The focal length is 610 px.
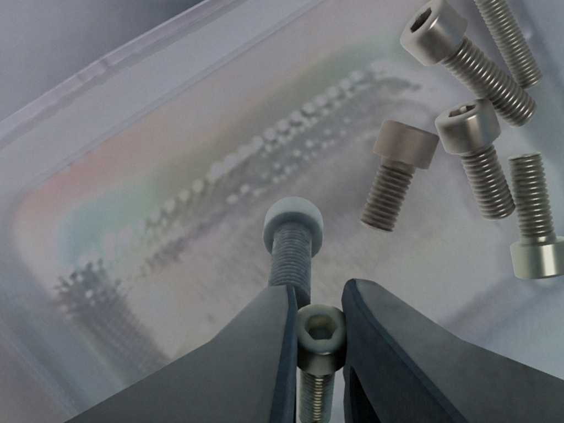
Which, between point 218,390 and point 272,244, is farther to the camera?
point 272,244

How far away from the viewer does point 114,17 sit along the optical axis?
0.129 metres

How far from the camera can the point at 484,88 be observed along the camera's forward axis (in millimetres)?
137

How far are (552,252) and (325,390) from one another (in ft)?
0.226

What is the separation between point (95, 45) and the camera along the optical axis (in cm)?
12.9

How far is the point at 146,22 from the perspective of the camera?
131 millimetres

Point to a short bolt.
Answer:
(466, 129)

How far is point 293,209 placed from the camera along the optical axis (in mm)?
127

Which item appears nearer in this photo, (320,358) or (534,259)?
(320,358)

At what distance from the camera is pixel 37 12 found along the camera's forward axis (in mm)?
126

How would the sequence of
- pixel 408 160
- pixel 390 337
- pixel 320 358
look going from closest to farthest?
pixel 390 337, pixel 320 358, pixel 408 160

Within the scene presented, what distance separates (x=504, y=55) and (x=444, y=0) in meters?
0.023

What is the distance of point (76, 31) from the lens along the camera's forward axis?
12.8 cm

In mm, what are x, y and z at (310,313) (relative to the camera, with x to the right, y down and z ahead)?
(5, 16, 97)

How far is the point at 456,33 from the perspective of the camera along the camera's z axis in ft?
0.422

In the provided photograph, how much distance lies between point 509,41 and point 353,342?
0.293 feet

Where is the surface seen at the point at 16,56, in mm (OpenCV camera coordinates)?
(-55, -32, 126)

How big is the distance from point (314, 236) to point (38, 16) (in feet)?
0.240
